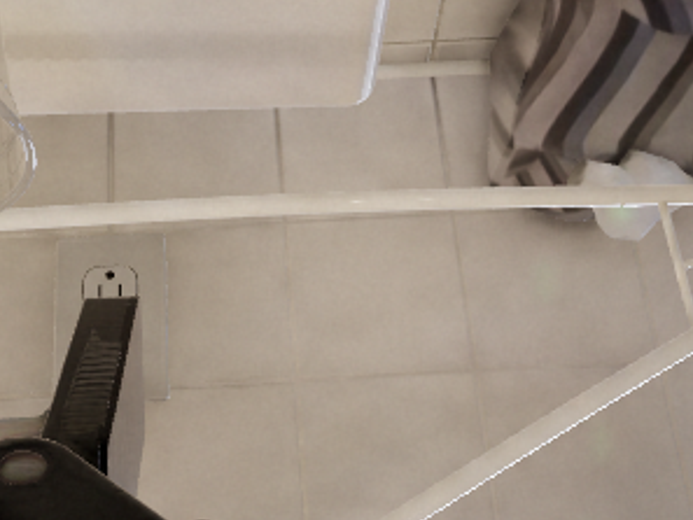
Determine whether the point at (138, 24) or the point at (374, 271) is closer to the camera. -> The point at (138, 24).
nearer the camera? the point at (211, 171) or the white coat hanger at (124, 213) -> The white coat hanger at (124, 213).
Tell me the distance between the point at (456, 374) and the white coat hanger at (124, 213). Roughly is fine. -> 37 centimetres.
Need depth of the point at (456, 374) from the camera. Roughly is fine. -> 75 centimetres.
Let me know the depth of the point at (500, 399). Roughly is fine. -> 74 centimetres.
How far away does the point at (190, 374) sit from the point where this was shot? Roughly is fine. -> 74 centimetres.
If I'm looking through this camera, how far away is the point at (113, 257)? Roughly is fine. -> 77 centimetres.
